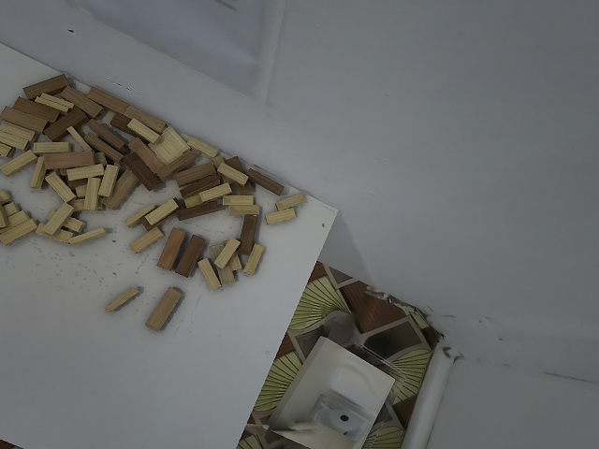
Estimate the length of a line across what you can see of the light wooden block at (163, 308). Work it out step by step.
Real size ≈ 6.6 cm
Opposite edges: (151, 328), (176, 290)
Size in pixels = √((176 - 151)² + (328 - 290)²) = 45 px
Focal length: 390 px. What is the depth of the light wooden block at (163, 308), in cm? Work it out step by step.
Distance from the camera = focal length × real size / size in pixels = 390 × 6.6 / 45 = 57.2 cm
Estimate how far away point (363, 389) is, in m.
1.091
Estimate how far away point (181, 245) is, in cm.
63.5
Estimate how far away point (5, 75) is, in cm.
64.2
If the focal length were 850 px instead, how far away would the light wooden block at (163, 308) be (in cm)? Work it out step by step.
Distance from the camera = focal length × real size / size in pixels = 850 × 6.6 / 45 = 124.7 cm
